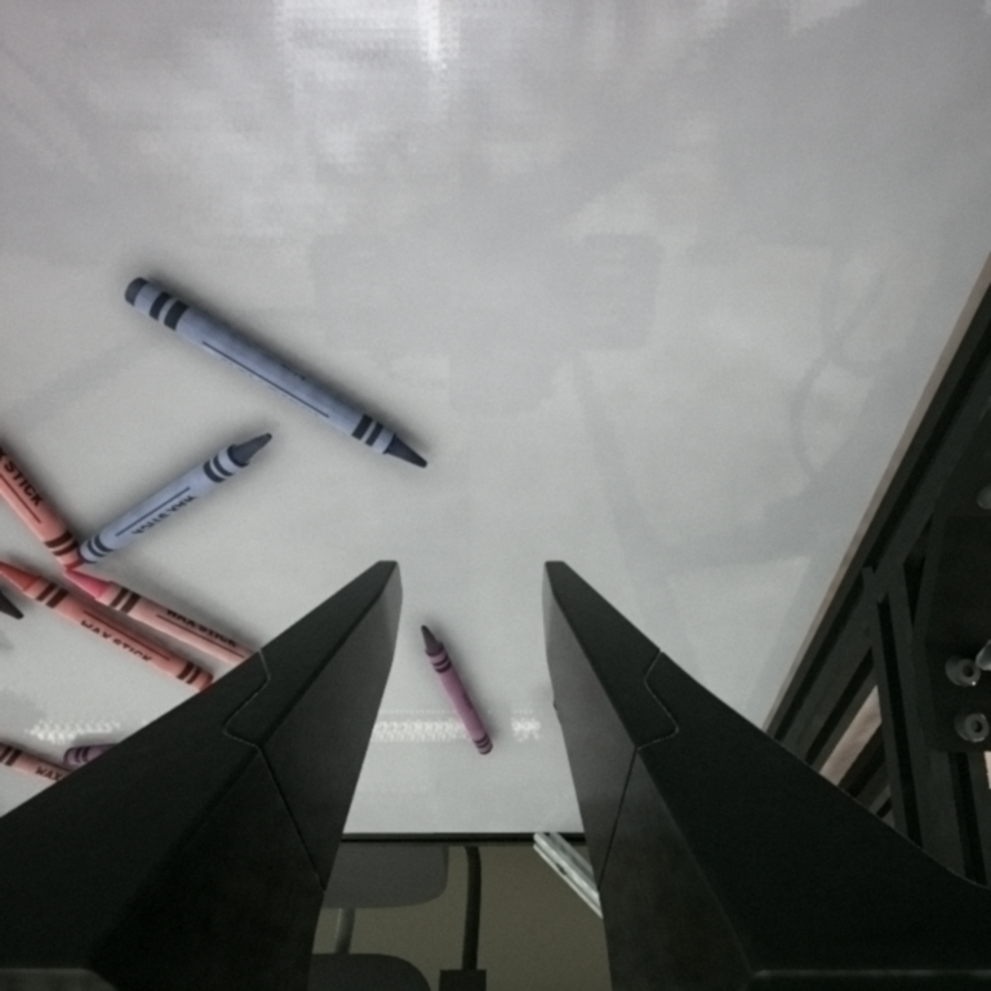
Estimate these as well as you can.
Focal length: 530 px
the blue crayon located at (226, 465) left-right relation to gripper ... left
fingertips → the pink crayon located at (136, 600) (centimetres) ... 16.4
TCP-closest point (57, 137) or the red crayon located at (100, 620) ... point (57, 137)
